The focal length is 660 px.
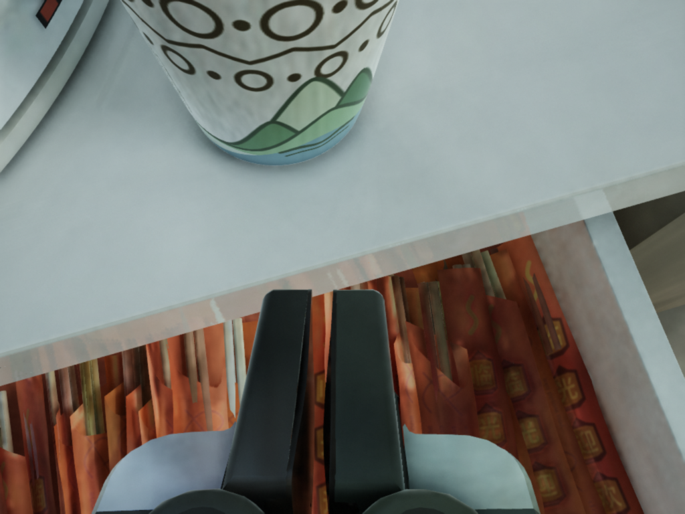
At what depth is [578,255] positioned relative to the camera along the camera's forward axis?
0.29 meters

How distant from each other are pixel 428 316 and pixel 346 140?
137mm

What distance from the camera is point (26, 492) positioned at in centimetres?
30.6

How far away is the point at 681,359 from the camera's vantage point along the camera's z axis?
3.508ft

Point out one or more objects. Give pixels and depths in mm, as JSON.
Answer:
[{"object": "long orange packet", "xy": [155, 367], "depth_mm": 314}, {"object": "red-orange packet", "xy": [463, 300], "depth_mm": 334}]

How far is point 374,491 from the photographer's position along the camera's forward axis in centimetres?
6.1

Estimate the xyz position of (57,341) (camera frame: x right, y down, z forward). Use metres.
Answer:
(-0.085, 0.025, 0.197)

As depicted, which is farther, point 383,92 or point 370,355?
point 383,92

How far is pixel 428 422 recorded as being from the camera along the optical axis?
31.8 centimetres

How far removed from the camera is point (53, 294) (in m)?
0.20

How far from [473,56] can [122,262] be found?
0.13 m

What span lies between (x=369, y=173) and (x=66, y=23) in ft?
0.35

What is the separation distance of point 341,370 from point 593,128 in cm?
17.6

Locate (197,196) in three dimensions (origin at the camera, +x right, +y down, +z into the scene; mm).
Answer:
(-46, -19, 210)

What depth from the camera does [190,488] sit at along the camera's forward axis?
0.06m

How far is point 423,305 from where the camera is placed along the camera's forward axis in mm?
330

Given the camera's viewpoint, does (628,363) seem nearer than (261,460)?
No

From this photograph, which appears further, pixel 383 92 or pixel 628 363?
pixel 628 363
